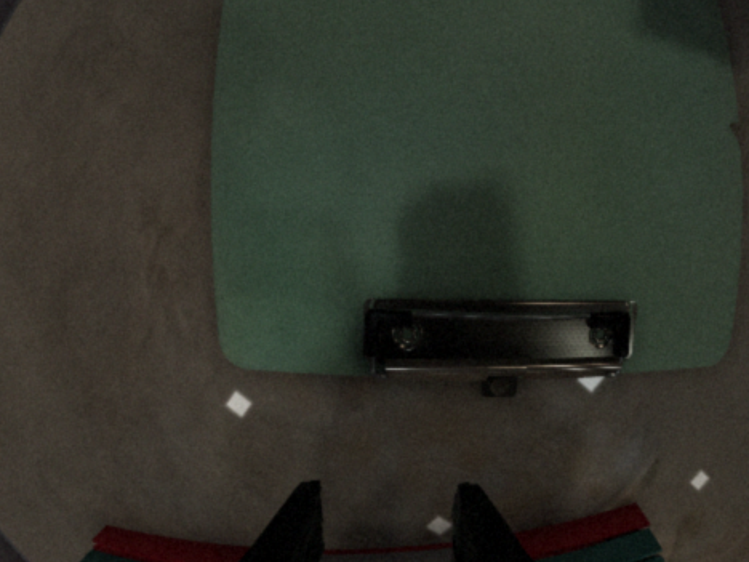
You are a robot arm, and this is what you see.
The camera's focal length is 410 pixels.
Query: Is the robot's tool lined up with the light green clipboard at [477, 119], allowing 0.04 metres of error?
Result: nope
Query: Compute the lateral displacement of the point at [644, 301] from the center of the fingertips. Tell me briefly.
Result: Best guess: 0.098 metres right.
Query: What forward advance puts the fingertips level with the light green clipboard at [477, 119]? Tell me briefly.
Result: Roughly 0.082 metres ahead of the tips.
Query: How much distance separates the camera from the point at [696, 104]? Tell me briefly.
Result: Close to 0.121 metres.
